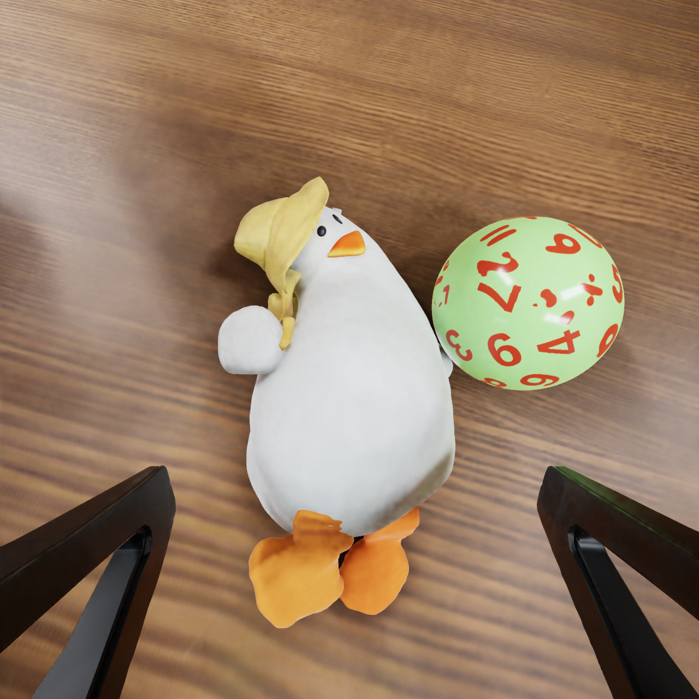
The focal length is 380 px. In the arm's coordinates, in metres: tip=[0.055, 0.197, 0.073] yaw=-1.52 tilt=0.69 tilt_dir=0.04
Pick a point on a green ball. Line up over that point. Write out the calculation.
Green ball: at (491, 311)
Spot straight below the gripper: (354, 470)
Error right in the image ≈ 0.045 m
Error up in the image ≈ 0.052 m
Image right, in the arm's axes = (cos(yaw), sin(yaw)) = (cos(-1.52), sin(-1.52)) = (0.051, -0.999)
Image up, in the arm's axes = (-sin(yaw), cos(yaw)) = (0.999, 0.051)
Move = error right × image right + error up × image up = 0.045 × (0.051, -0.999) + 0.052 × (0.999, 0.051) = (0.054, -0.042) m
New position = tip + move = (0.055, 0.197) + (0.054, -0.042) = (0.109, 0.155) m
Distance to move = √(0.054² + (-0.042)²) = 0.068 m
Lined up before moving (within 0.02 m)? 0.068 ≥ 0.02, so no
